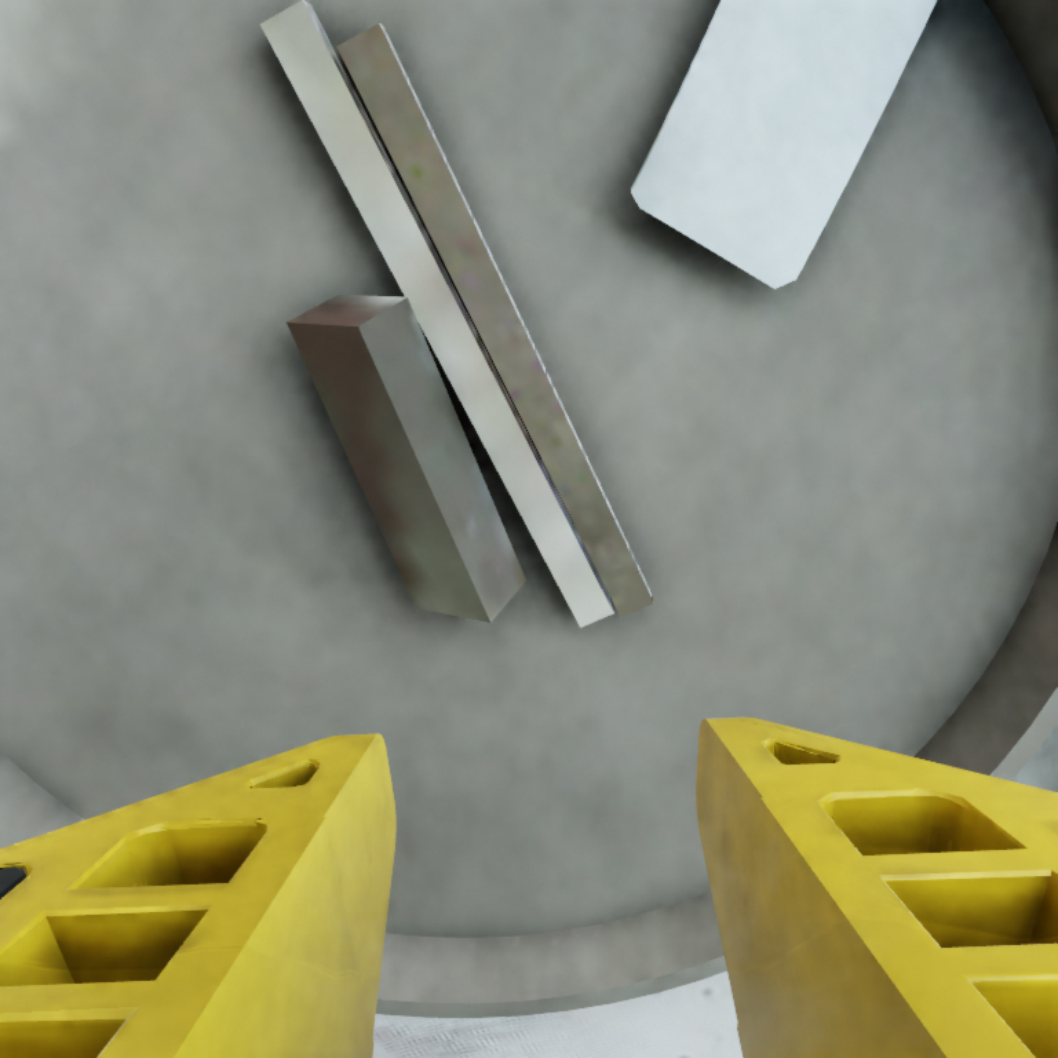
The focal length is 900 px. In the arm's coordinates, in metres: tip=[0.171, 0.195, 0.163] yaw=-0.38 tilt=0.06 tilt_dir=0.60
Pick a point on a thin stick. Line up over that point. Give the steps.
Thin stick: pixel (594, 509)
Going straight down, the gripper lands at: (520, 503)
Error right in the picture ~ 0.014 m
Error up in the picture ~ -0.002 m
Picture right, in the arm's axes = (cos(yaw), sin(yaw)) = (cos(-0.38), sin(-0.38)) = (0.929, -0.371)
Picture up, in the arm's axes = (-sin(yaw), cos(yaw)) = (0.371, 0.929)
Move = error right * picture right + error up * picture up = 0.014 * (0.929, -0.371) + (-0.002) * (0.371, 0.929) = (0.012, -0.007) m
Goal = tip + move = (0.171, 0.195) + (0.012, -0.007) = (0.183, 0.188) m
Distance to move = sqrt(0.012**2 + (-0.007)**2) = 0.014 m
Lined up to begin with (within 0.02 m)? 0.014 < 0.02, so yes
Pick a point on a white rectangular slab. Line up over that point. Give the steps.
White rectangular slab: pixel (795, 91)
Going straight down, the gripper lands at: (520, 503)
Error right in the picture ~ 0.044 m
Error up in the picture ~ 0.064 m
Picture right, in the arm's axes = (cos(yaw), sin(yaw)) = (cos(-0.38), sin(-0.38)) = (0.929, -0.371)
Picture up, in the arm's axes = (-sin(yaw), cos(yaw)) = (0.371, 0.929)
Move = error right * picture right + error up * picture up = 0.044 * (0.929, -0.371) + 0.064 * (0.371, 0.929) = (0.065, 0.043) m
Goal = tip + move = (0.171, 0.195) + (0.065, 0.043) = (0.236, 0.238) m
Distance to move = sqrt(0.065**2 + 0.043**2) = 0.078 m
Lined up to begin with (within 0.02 m)? 0.078 >= 0.02, so no
